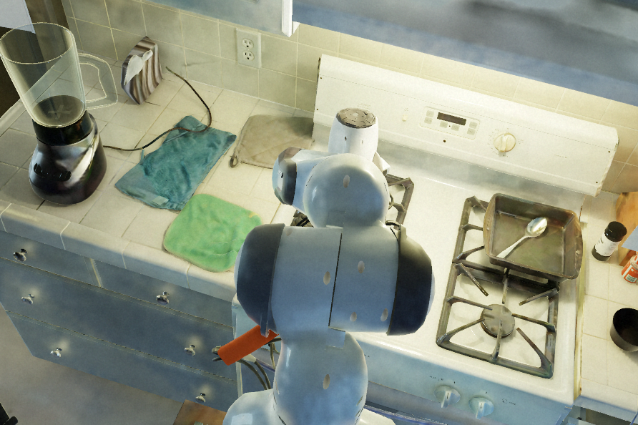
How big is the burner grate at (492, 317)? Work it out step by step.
Real size ≈ 26.1 cm
Edge pixels: (442, 306), (557, 333)
Apparent size = √((557 - 442)² + (333 - 306)²) = 118 px
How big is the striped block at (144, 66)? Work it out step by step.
Real size ≈ 15.0 cm
Edge pixels: (125, 91), (157, 50)
Apparent size = √((157 - 125)² + (91 - 50)²) = 52 px
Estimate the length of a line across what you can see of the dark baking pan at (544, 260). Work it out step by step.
Real size ≈ 24.1 cm
Edge pixels: (482, 226), (582, 250)
Apparent size = √((582 - 482)² + (250 - 226)²) = 103 px
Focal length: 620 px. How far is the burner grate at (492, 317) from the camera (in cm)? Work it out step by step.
Depth = focal length × real size / apparent size = 620 × 26.1 / 118 = 137.1 cm
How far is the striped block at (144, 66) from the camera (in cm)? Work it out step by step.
Depth = focal length × real size / apparent size = 620 × 15.0 / 52 = 178.8 cm
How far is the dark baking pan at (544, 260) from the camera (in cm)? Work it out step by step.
Depth = focal length × real size / apparent size = 620 × 24.1 / 103 = 145.1 cm
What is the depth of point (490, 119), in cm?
151.6
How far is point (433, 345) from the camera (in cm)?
135.1
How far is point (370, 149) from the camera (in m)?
1.05
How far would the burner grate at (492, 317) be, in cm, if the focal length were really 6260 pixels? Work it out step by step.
Depth = focal length × real size / apparent size = 6260 × 26.1 / 118 = 1384.6 cm
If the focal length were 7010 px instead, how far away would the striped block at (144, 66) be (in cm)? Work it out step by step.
Depth = focal length × real size / apparent size = 7010 × 15.0 / 52 = 2022.1 cm
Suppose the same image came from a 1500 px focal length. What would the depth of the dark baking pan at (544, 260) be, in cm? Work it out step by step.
Depth = focal length × real size / apparent size = 1500 × 24.1 / 103 = 351.0 cm
